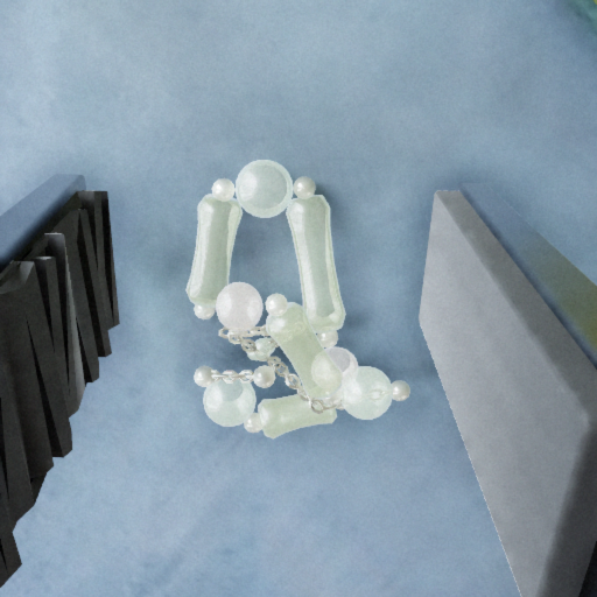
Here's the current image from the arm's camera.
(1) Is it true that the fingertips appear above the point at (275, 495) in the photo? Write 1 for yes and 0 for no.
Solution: 1
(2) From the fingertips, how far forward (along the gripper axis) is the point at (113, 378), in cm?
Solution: 0.5
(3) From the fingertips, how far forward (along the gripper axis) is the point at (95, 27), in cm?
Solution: 1.5
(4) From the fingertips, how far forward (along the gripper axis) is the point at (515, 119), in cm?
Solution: 1.1
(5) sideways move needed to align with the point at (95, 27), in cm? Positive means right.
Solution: -2.3
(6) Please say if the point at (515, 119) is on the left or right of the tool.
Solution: right
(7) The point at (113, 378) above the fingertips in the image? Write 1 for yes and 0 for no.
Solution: 0
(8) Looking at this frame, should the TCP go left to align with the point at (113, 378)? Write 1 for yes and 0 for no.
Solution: 1
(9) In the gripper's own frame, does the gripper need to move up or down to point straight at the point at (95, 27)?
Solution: up
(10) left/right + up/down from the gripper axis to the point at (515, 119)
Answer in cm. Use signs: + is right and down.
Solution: [3.4, -1.5]
